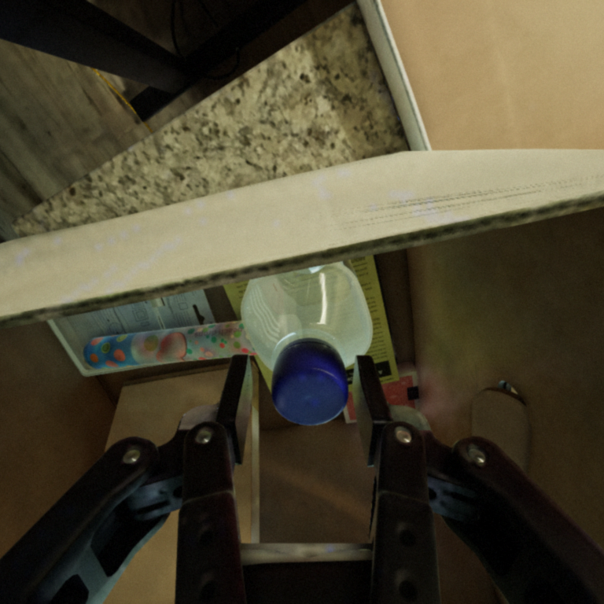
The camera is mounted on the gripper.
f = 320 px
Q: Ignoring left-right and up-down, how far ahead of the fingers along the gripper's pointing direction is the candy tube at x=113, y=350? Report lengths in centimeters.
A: The candy tube is 15 centimeters ahead.
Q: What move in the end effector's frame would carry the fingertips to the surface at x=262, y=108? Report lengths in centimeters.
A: Using the gripper's own axes, the move from the fingertips to the surface at x=262, y=108 is 3 centimeters to the left, 11 centimeters up and 20 centimeters forward.
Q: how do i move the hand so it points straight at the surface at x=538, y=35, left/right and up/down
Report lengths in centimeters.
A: About 18 centimeters to the right and 16 centimeters up.
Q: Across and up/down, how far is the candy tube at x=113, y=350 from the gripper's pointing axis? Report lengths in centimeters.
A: The alignment correction needed for the candy tube at x=113, y=350 in gripper coordinates is 18 centimeters to the left and 9 centimeters down.
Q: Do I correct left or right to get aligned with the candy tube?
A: The answer is left.
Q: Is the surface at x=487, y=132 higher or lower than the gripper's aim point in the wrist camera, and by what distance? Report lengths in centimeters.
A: The surface at x=487, y=132 is 9 centimeters up.
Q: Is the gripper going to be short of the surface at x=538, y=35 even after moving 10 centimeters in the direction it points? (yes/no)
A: yes
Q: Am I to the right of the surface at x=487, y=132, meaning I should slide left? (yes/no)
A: no
